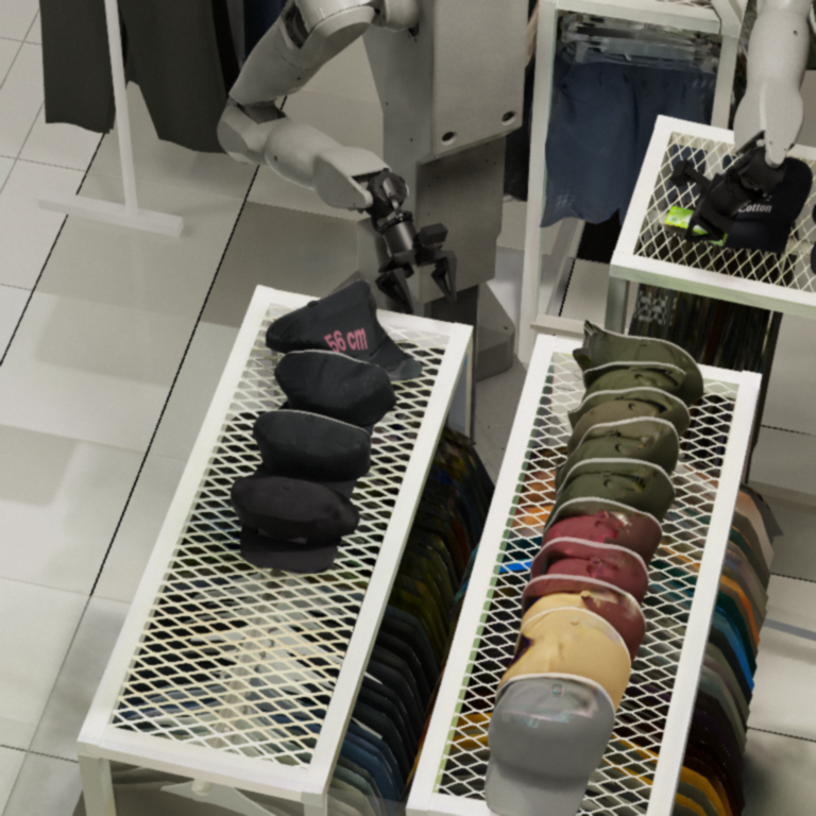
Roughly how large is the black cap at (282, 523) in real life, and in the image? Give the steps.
True size ≈ 18.5 cm
Edge pixels: (238, 516), (349, 535)
Apparent size = √((349 - 238)² + (535 - 516)²) = 113 px
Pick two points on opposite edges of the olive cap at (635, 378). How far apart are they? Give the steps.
True size ≈ 17.1 cm
Edge pixels: (584, 383), (685, 375)
Apparent size = √((685 - 584)² + (383 - 375)²) = 101 px
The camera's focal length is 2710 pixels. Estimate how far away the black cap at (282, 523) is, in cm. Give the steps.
Depth = focal length · true size / apparent size = 2710 · 18.5 / 113 = 443.7 cm
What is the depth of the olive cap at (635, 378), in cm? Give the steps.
Depth = focal length · true size / apparent size = 2710 · 17.1 / 101 = 458.8 cm
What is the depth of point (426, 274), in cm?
520.6
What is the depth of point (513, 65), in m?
4.793
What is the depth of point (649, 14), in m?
5.297
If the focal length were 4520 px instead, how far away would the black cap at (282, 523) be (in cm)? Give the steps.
Depth = focal length · true size / apparent size = 4520 · 18.5 / 113 = 740.0 cm
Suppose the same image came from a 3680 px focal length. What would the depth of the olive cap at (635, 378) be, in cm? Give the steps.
Depth = focal length · true size / apparent size = 3680 · 17.1 / 101 = 623.0 cm
